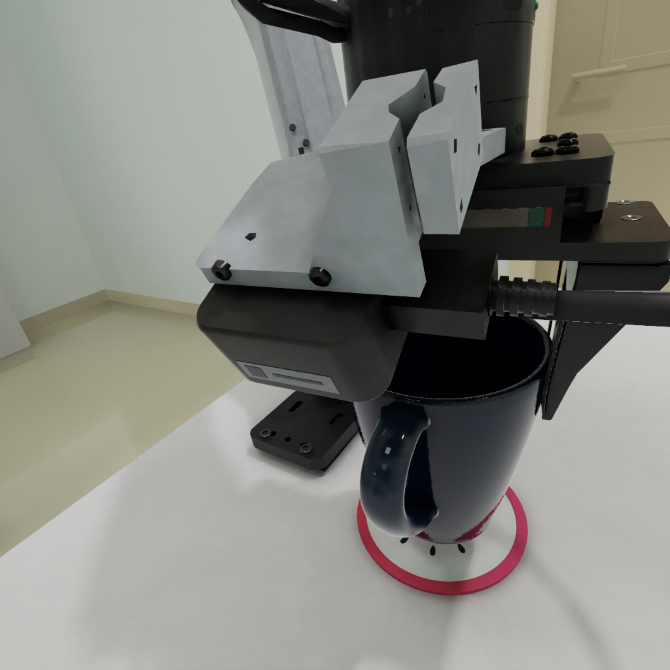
Operator: Which one is farther, camera-wise: the spot at (482, 326) or the spot at (197, 476)?
Robot: the spot at (197, 476)
Operator: Measure how much further back the spot at (59, 432) is relative to the spot at (355, 41).
Robot: about 1610 millimetres
Operator: camera to the spot at (458, 517) distance pls
Robot: about 180 millimetres
Operator: In this image, which is closer: the spot at (530, 19) or the spot at (245, 393)?
Robot: the spot at (530, 19)
Operator: Quick check: how far is the spot at (458, 517) from the spot at (197, 476)?
Robot: about 205 millimetres
